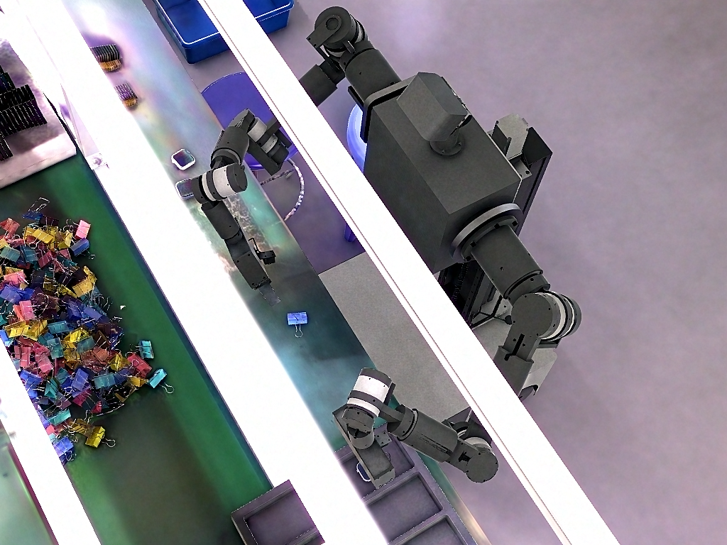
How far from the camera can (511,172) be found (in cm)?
208.0

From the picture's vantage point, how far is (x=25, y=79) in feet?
8.780

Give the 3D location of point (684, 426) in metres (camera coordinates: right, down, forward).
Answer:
(0.966, 0.462, 3.190)

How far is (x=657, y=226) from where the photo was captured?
352.1 cm

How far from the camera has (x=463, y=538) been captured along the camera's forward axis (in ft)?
7.193

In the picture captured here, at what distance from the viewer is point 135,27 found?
279.9 centimetres

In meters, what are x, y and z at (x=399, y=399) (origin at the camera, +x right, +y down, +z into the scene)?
(0.095, 0.337, 2.820)

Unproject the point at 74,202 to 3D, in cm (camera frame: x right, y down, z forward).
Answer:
(-69.8, -16.9, 256.2)

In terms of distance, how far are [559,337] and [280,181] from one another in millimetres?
1658

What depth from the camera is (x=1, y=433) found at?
7.399ft

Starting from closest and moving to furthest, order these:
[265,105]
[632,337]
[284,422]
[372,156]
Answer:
[284,422], [372,156], [265,105], [632,337]

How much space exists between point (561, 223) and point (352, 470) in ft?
4.990

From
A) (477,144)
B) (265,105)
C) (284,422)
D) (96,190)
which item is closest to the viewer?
(284,422)

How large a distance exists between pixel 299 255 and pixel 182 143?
0.428 metres

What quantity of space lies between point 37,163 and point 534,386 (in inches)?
60.52

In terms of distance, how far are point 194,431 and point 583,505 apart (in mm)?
1286

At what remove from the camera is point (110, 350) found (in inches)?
92.46

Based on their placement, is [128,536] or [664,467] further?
[664,467]

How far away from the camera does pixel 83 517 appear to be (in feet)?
5.697

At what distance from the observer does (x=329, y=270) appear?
2.987m

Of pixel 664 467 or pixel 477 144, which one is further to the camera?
pixel 664 467

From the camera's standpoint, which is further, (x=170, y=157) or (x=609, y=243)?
(x=609, y=243)

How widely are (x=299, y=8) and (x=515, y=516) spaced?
1.964 m
